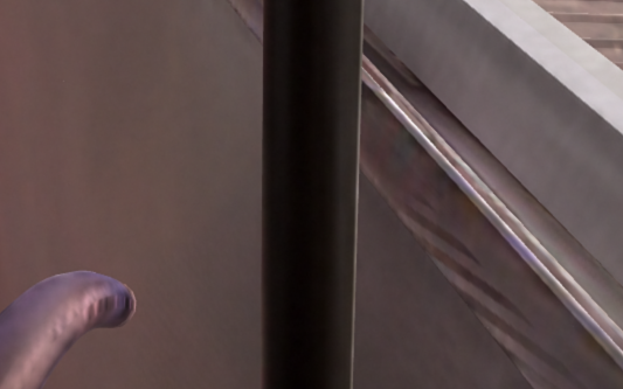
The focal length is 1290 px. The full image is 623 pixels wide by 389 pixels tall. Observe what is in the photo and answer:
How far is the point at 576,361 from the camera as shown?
0.32 meters

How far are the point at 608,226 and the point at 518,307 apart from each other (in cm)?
4.6

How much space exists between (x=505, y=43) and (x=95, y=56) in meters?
0.46

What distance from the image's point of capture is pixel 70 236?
98.7cm

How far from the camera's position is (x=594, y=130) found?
377 millimetres

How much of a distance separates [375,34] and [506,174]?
0.10 meters

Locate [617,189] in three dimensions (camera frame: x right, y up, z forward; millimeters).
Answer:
(88, 1, 369)

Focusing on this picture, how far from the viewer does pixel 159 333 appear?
2.432 feet

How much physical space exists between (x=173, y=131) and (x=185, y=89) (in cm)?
3.7

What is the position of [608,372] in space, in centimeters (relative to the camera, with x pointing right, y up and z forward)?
(7.1, -4.2, 31.0)

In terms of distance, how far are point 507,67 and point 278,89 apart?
353mm

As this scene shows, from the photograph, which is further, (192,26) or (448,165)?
(192,26)

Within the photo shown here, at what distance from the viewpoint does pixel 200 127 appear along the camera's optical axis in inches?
24.27

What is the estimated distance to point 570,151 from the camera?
390 millimetres

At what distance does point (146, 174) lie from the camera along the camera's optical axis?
731 millimetres

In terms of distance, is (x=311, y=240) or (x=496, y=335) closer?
(x=311, y=240)

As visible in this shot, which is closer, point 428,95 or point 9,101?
point 428,95

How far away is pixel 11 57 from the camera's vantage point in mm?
1192

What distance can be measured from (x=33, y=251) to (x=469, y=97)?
0.80 meters

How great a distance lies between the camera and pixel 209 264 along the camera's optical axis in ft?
2.06

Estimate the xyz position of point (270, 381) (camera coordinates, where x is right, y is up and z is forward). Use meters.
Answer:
(-0.003, -0.012, 0.081)

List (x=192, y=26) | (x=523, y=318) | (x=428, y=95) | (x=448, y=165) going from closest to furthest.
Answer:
(x=523, y=318)
(x=448, y=165)
(x=428, y=95)
(x=192, y=26)

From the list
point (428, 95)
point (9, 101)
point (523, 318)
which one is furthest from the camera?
point (9, 101)
